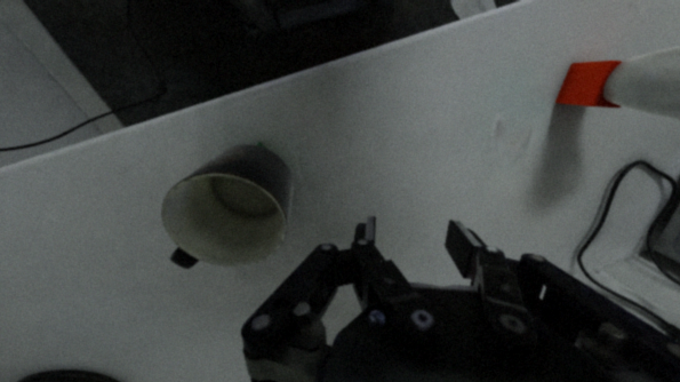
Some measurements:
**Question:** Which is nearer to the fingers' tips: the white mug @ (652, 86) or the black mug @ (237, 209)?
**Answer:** The black mug.

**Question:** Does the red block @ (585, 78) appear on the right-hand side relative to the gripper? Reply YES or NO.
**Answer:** YES.

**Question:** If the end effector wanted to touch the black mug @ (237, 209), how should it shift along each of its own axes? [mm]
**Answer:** 186 millimeters left, 21 millimeters down, 80 millimeters forward.

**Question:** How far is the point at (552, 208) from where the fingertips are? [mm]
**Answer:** 419 millimeters.

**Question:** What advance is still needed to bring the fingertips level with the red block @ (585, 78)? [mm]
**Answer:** 190 millimeters.

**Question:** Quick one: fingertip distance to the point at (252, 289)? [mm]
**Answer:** 347 millimeters.

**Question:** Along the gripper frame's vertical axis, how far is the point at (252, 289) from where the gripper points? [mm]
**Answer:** 200 millimeters down.

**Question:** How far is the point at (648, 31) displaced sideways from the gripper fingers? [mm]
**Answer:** 329 millimeters right.

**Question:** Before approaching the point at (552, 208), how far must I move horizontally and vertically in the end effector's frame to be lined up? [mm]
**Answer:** 308 millimeters right, 81 millimeters down.

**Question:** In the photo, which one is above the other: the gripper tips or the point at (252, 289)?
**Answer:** The gripper tips.

